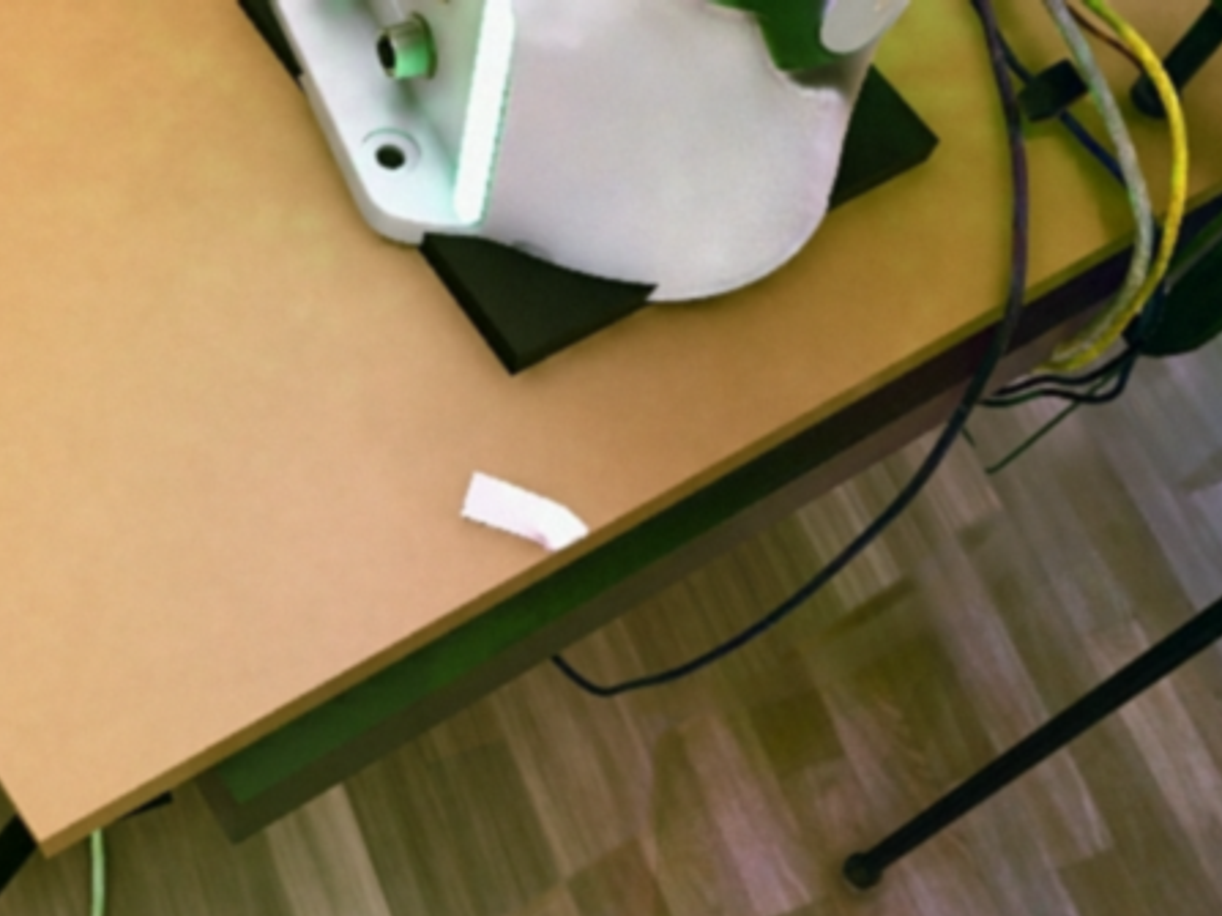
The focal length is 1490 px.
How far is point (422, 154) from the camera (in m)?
0.425
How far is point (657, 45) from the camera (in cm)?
36.0
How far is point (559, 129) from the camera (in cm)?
38.5
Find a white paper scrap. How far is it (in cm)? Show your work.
Position in the image: (545, 529)
Opposite edges: (467, 493), (582, 538)
Span in pixels = sqrt((582 - 467)^2 + (538 - 493)^2) = 123 px
True span ≈ 3.3 cm
Distance from the camera = focal length * true span / span in pixels = 1490 * 3.3 / 123 = 40.0 cm
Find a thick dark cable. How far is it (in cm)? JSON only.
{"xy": [766, 622], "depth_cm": 63.8}
